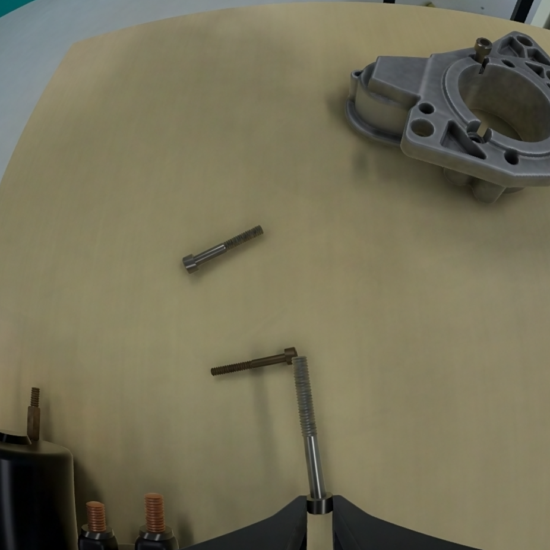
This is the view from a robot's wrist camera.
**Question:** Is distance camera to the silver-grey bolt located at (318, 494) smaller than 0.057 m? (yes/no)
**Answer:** no

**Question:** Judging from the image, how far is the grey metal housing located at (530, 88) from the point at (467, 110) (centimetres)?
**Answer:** 6 cm

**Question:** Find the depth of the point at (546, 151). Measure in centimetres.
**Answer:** 12 cm

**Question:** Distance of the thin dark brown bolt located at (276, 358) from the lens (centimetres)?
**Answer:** 15 cm

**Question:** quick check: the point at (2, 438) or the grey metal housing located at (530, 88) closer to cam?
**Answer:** the point at (2, 438)

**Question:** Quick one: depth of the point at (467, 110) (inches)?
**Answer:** 5 in

